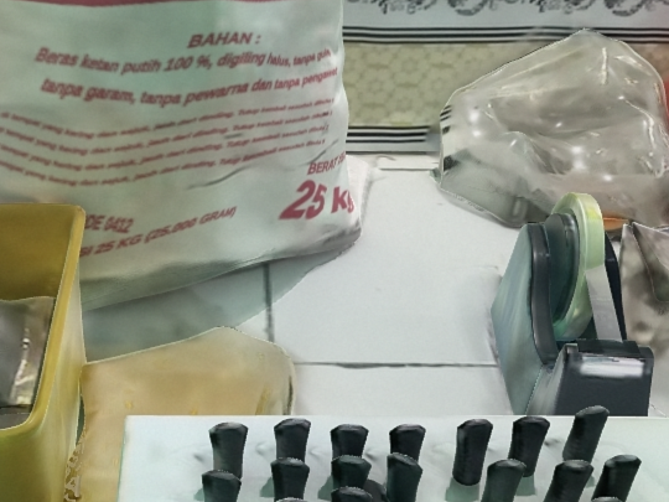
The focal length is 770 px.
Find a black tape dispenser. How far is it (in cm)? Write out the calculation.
Location: (576, 274)
Edges: (494, 332), (621, 301)
Apparent size = sqrt((621 - 494)^2 + (332 - 301)^2) = 131 px
Physical size: about 8.7 cm
Depth = focal length * physical size / apparent size = 770 * 8.7 / 131 = 51.1 cm
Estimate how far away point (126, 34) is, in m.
0.448
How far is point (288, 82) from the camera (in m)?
0.498
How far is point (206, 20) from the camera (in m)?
0.448
